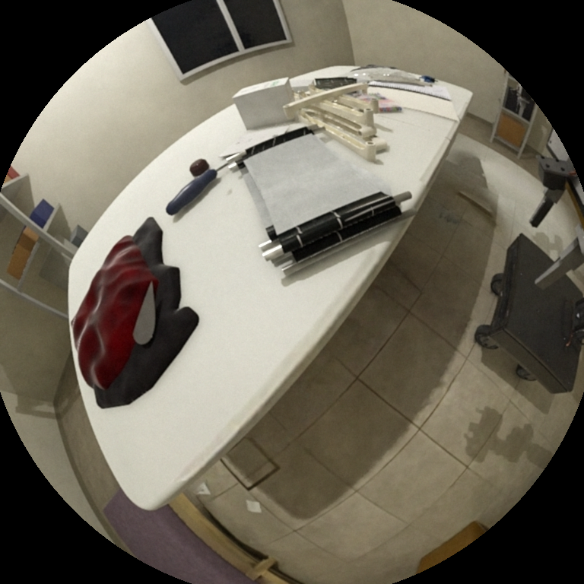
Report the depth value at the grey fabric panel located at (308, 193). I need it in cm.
About 23.7cm.
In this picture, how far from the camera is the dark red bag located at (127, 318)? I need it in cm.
About 23.1cm.
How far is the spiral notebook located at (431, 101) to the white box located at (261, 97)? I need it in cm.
About 51.9cm.
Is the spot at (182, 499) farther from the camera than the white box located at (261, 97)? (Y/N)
Y.
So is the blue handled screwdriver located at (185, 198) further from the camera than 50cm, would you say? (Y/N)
N.
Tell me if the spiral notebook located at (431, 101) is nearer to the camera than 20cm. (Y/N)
N.
